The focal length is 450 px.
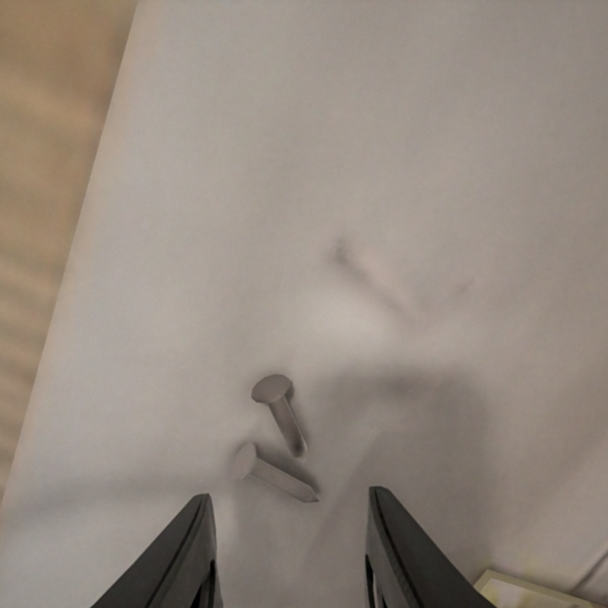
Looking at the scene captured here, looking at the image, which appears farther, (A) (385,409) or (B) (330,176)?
(A) (385,409)

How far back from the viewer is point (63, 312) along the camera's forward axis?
10.0 centimetres

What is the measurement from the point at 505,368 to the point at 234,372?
0.065 m

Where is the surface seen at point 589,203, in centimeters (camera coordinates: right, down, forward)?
(6.0, -2.1, 9.5)

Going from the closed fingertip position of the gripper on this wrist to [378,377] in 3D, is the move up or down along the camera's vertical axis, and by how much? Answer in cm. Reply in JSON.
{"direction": "up", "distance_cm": 2.7}

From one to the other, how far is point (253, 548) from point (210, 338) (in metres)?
0.067

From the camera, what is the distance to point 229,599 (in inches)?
5.31

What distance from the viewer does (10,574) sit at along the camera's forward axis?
12.8cm

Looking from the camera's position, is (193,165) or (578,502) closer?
(193,165)

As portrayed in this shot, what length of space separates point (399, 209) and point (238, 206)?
0.110 feet

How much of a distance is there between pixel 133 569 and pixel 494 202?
3.66 inches

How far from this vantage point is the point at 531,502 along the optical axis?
125mm

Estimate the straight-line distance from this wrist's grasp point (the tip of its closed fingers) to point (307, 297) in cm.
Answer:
4.7

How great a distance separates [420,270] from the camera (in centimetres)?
9.9

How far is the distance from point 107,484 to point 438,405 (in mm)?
88

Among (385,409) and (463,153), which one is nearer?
(463,153)

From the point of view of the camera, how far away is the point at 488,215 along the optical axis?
0.311ft

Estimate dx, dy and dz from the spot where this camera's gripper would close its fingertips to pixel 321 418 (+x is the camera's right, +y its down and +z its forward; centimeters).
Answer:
(0.8, -1.6, 1.9)

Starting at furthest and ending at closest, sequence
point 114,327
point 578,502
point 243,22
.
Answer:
point 578,502 → point 114,327 → point 243,22

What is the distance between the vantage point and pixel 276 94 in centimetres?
8.5

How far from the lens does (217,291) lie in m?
0.099

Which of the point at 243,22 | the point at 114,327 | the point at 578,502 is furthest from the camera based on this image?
the point at 578,502

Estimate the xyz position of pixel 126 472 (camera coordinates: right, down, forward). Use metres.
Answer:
(-0.046, 0.044, 0.116)

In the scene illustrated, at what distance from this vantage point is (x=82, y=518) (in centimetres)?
12.2

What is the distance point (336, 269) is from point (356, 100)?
0.034 m

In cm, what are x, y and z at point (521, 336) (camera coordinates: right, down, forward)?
(5.1, 0.8, 10.6)

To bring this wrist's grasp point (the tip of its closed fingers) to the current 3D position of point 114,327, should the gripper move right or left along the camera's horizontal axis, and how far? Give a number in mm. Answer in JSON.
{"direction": "left", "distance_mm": 39}
